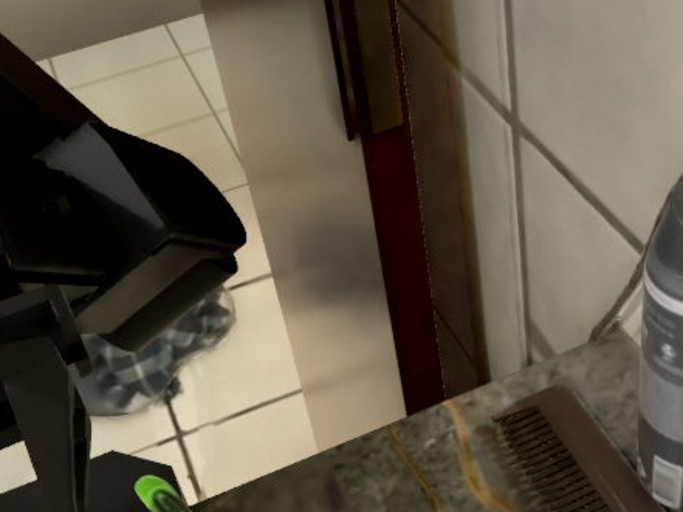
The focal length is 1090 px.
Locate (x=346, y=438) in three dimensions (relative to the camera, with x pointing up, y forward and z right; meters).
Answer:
(-0.194, 1.155, 0.006)

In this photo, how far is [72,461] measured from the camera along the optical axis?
0.375m

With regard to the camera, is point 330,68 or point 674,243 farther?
point 330,68

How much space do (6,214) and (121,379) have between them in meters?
1.281

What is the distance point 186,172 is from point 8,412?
327 mm

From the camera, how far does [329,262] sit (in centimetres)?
83.4

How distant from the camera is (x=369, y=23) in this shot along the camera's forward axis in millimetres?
536

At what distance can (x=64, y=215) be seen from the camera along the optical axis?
0.566 metres

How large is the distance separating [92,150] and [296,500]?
0.772 feet

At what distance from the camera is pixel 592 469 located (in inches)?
18.92

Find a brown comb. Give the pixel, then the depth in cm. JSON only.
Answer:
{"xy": [561, 412], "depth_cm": 50.9}

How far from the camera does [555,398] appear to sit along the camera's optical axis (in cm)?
51.6

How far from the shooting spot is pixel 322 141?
68.8 cm

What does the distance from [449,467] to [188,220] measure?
22.9 cm

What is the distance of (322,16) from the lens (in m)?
0.550

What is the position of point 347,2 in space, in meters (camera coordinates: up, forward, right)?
(0.122, 0.526, 0.003)
